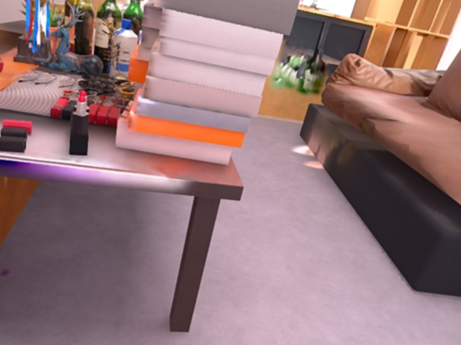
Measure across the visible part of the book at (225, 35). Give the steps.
True size ≈ 19.4 cm
Opposite edges: (161, 21), (280, 47)
Apparent size = sqrt((280 - 161)^2 + (47 - 21)^2) = 122 px
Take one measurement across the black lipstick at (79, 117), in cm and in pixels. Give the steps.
True size ≈ 6.7 cm
Opposite edges: (79, 135), (81, 96)
Apparent size = sqrt((81 - 79)^2 + (135 - 96)^2) = 39 px
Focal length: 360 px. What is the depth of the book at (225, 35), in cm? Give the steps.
Distance from the camera = focal length * true size / apparent size = 360 * 19.4 / 122 = 57.2 cm
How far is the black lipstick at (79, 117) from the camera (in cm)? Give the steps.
Distance from the camera = focal length * true size / apparent size = 360 * 6.7 / 39 = 61.8 cm
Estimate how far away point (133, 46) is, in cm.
114.1
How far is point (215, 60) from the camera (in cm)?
59.6
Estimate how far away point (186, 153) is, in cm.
71.8
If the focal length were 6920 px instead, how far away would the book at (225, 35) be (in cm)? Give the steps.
Distance from the camera = focal length * true size / apparent size = 6920 * 19.4 / 122 = 1100.4 cm
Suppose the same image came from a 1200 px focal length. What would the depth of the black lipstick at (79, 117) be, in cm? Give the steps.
Distance from the camera = focal length * true size / apparent size = 1200 * 6.7 / 39 = 206.2 cm
